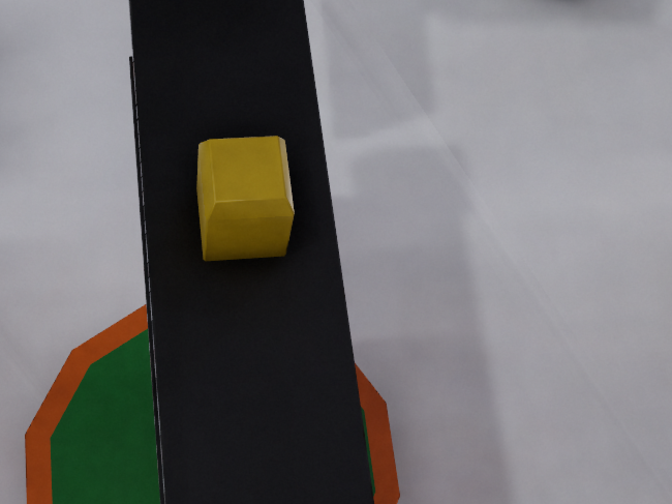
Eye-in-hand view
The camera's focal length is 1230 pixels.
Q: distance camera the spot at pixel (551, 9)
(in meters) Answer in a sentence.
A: The depth of the spot at pixel (551, 9) is 0.431 meters.
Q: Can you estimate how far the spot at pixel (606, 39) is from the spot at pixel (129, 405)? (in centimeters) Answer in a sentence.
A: Going straight from the spot at pixel (129, 405) to the spot at pixel (606, 39) covers 22.0 centimeters.
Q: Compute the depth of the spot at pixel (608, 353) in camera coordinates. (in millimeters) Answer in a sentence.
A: Seen from the camera, the spot at pixel (608, 353) lies at a depth of 377 millimeters.
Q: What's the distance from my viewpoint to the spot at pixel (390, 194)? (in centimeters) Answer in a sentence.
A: In camera coordinates, the spot at pixel (390, 194) has a depth of 39.2 centimeters.
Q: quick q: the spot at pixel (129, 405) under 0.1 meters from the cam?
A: no
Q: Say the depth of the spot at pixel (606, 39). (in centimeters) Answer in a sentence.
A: The range from the camera to the spot at pixel (606, 39) is 42.8 centimeters.
